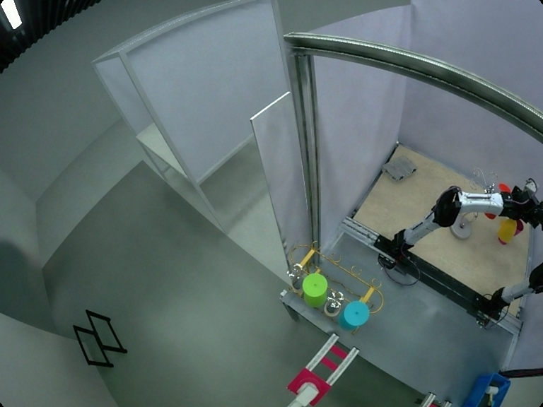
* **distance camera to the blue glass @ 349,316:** 583 millimeters
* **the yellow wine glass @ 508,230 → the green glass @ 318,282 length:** 883 millimeters
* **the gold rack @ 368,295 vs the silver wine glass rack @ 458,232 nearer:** The gold rack
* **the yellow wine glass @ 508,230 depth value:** 619 millimeters
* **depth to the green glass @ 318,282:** 664 millimeters
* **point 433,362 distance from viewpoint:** 641 millimeters
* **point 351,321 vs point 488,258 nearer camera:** Point 351,321
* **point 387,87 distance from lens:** 826 millimeters
